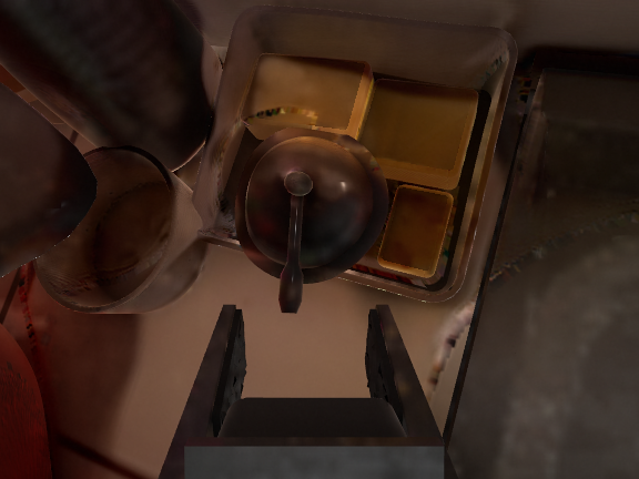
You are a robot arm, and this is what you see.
The z-distance from the camera to the point at (375, 175) is 0.189 m.
The amber rectangular block seen at (445, 116) sits 0.188 m from the camera.
The camera depth at the point at (227, 119) is 0.220 m.
